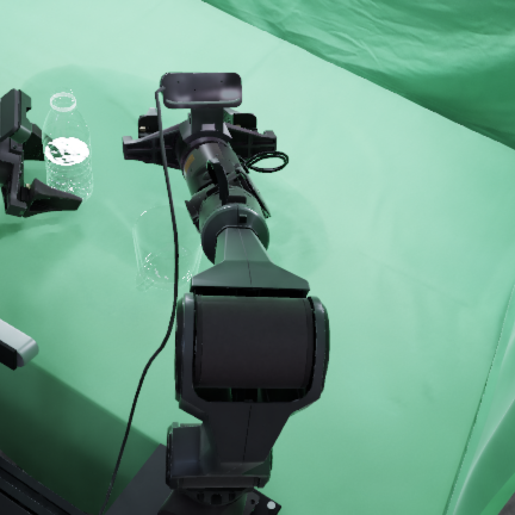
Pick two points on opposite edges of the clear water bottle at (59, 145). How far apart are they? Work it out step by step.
Actual size ≈ 5.9 cm
Endpoints: (42, 147), (90, 143)
Size in the image = √((90 − 42)² + (147 − 143)²) = 48 px
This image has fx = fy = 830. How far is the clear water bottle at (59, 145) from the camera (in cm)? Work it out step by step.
Distance from the camera = focal length × actual size ÷ size in the image = 830 × 5.9 ÷ 48 = 102.0 cm
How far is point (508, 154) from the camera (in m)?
1.367
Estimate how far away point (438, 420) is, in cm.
102.0
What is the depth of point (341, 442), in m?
0.978
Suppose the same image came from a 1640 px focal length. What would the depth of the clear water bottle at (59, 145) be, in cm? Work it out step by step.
Distance from the camera = focal length × actual size ÷ size in the image = 1640 × 5.9 ÷ 48 = 201.6 cm
